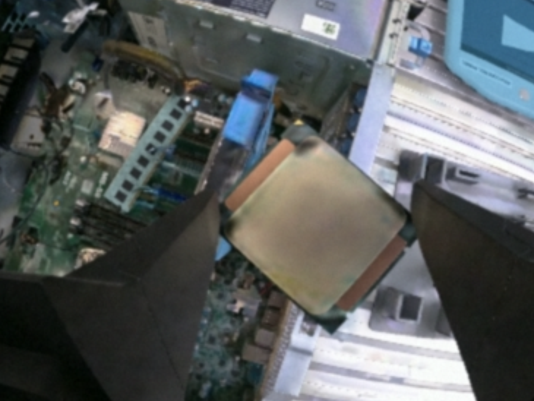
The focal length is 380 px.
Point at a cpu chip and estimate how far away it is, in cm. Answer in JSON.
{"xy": [335, 217], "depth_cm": 11.3}
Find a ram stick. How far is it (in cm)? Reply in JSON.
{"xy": [135, 179], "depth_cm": 36.1}
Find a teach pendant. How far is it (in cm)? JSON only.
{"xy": [514, 54], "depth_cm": 44.4}
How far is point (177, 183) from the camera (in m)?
0.37
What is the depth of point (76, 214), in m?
0.34
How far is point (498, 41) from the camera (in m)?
0.44
